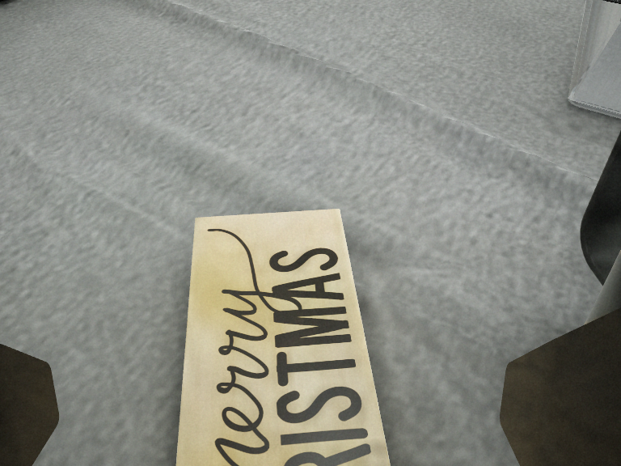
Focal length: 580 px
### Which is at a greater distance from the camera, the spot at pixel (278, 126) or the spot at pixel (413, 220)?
the spot at pixel (278, 126)

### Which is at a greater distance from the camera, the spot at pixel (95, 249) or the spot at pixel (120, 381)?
the spot at pixel (95, 249)

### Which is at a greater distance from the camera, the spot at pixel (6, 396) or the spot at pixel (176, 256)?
the spot at pixel (176, 256)

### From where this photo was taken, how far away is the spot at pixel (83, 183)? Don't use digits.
twenty-five centimetres

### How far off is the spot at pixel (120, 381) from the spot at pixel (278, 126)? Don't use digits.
fifteen centimetres

